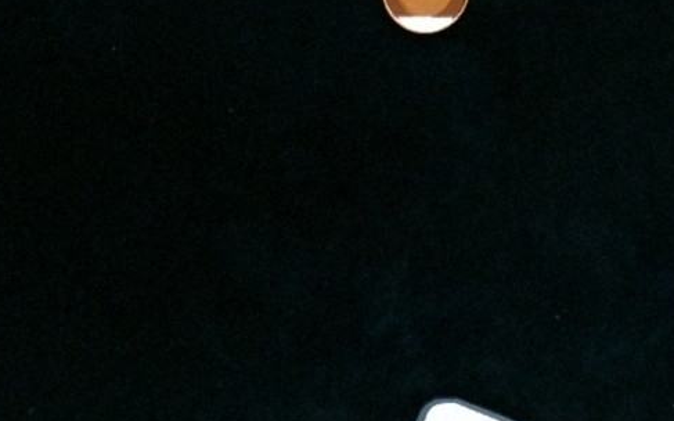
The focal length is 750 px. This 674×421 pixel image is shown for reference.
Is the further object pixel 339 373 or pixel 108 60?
pixel 339 373

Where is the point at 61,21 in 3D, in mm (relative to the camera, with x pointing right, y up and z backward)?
(-98, 67, -266)

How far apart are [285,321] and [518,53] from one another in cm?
13.2

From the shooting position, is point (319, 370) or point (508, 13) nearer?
point (508, 13)

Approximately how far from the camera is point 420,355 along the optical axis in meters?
0.292

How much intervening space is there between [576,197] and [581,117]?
0.099 feet

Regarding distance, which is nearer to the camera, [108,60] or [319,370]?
[108,60]

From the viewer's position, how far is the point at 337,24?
269 millimetres

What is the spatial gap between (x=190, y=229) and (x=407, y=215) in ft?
0.268

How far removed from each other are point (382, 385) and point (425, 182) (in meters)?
0.082

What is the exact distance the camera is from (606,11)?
271 mm

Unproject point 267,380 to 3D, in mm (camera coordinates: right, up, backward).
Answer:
(-27, -66, -292)

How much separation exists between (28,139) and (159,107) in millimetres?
49

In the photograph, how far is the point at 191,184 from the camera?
27.8 centimetres

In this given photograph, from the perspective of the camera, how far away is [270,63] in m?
0.271

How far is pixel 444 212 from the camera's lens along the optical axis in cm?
28.2

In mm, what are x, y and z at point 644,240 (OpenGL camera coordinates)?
(117, -11, -286)

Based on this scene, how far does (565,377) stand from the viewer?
0.296 metres

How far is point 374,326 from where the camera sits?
290mm

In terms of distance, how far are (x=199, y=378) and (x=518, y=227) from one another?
0.444 feet

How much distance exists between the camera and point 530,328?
0.292m
